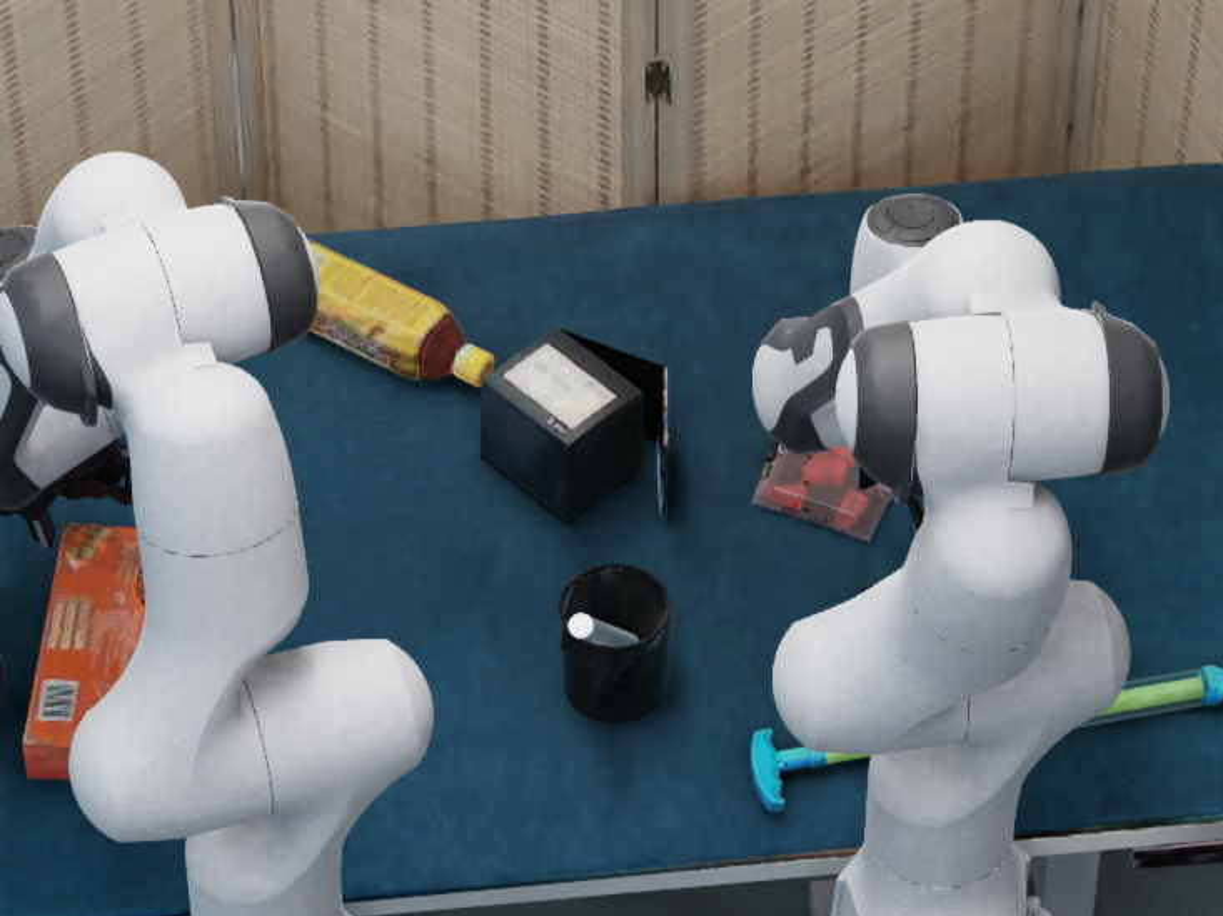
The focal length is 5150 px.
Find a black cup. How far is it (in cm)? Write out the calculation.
Pixel: (599, 674)
Edge pixels: (614, 563), (614, 723)
Apparent span = 723 - 563 = 160 px
Real span ≈ 12.7 cm
Depth = focal length · real span / apparent span = 5150 · 12.7 / 160 = 408.8 cm
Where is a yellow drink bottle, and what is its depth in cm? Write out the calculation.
Pixel: (362, 302)
Edge pixels: (358, 353), (394, 280)
Apparent span = √((394 - 358)² + (353 - 280)²) = 81 px
Real span ≈ 6.8 cm
Depth = focal length · real span / apparent span = 5150 · 6.8 / 81 = 432.3 cm
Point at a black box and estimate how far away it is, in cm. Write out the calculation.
Pixel: (559, 426)
Edge pixels: (573, 333), (573, 520)
Apparent span = 520 - 333 = 187 px
Real span ≈ 15.3 cm
Depth = focal length · real span / apparent span = 5150 · 15.3 / 187 = 421.4 cm
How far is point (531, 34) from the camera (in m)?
4.422
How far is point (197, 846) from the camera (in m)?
3.686
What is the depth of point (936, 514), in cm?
341.0
